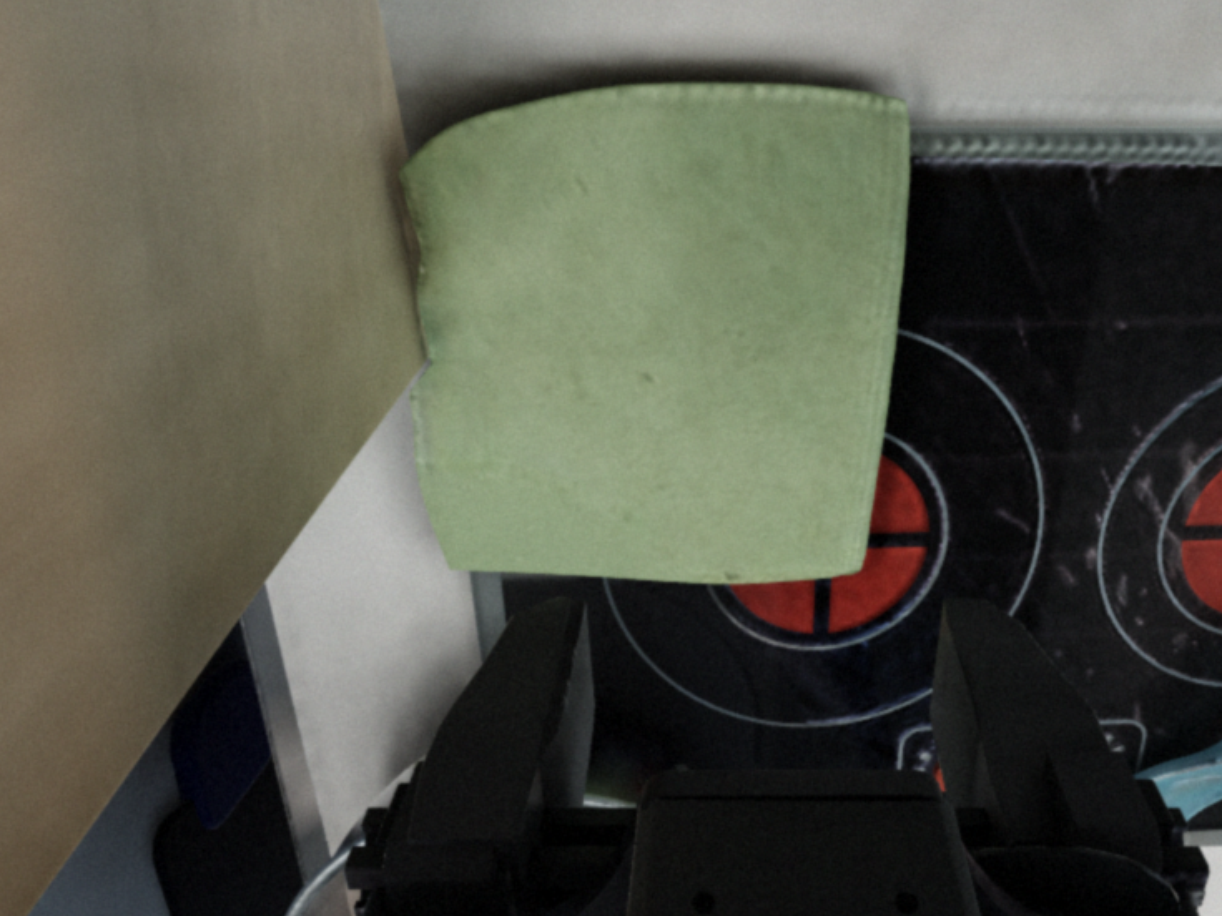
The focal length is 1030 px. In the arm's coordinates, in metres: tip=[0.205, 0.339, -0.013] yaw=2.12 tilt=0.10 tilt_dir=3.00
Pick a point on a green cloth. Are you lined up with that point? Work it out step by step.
Green cloth: pixel (655, 263)
Going straight down, the gripper lands at: (735, 474)
Offset right in the image ≈ -0.016 m
Offset up in the image ≈ 0.046 m
Image right, in the arm's axes = (cos(yaw), sin(yaw)) = (cos(2.12), sin(2.12)) = (-0.522, 0.853)
Image up, in the arm's axes = (-sin(yaw), cos(yaw)) = (-0.853, -0.522)
Move = offset right × image right + offset up × image up = -0.016 × (-0.522, 0.853) + 0.046 × (-0.853, -0.522) = (-0.031, -0.038) m
Target = tip + move = (0.205, 0.339) + (-0.031, -0.038) = (0.174, 0.301) m
Length of the move = √((-0.031)² + (-0.038)²) = 0.049 m
Lined up (within 0.02 m)? 0.049 ≥ 0.02, so no
